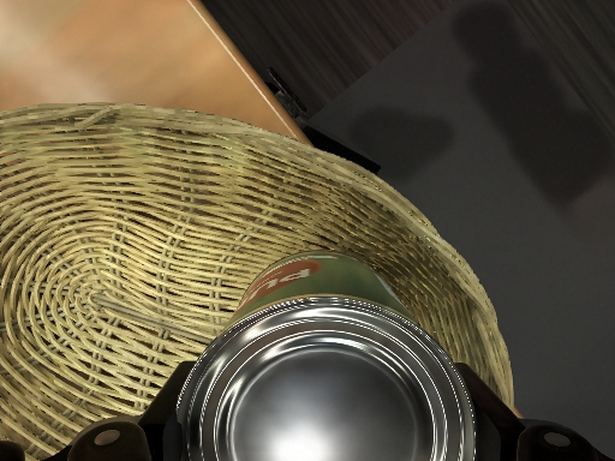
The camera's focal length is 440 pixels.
- Need the closer of the spot at pixel (566, 351) and the pale yellow basket located at (453, 281) to the camera.
= pale yellow basket located at (453, 281)
- Need the closer of the spot at pixel (449, 82) and the spot at pixel (147, 301) to the camera.
= spot at pixel (147, 301)
- Need the closer of the spot at pixel (416, 88) and the spot at pixel (350, 365) to the camera.
= spot at pixel (350, 365)
